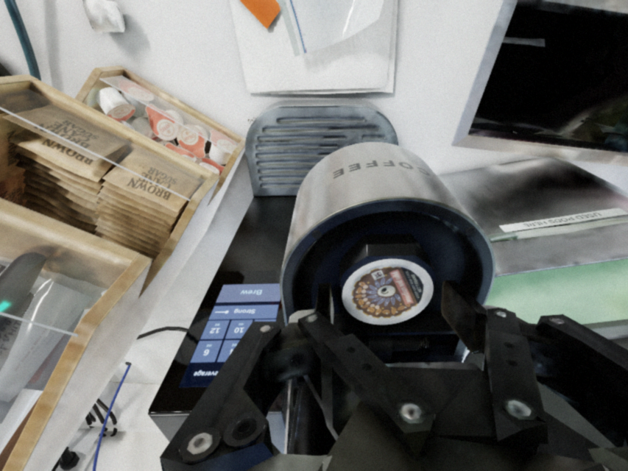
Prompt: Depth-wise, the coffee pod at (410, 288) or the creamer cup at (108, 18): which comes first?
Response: The coffee pod.

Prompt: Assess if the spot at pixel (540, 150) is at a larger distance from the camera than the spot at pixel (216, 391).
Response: Yep.

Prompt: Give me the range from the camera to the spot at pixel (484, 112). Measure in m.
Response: 0.633 m.

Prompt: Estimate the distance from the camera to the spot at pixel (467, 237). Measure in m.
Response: 0.136 m.

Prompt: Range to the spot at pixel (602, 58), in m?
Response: 0.536 m.

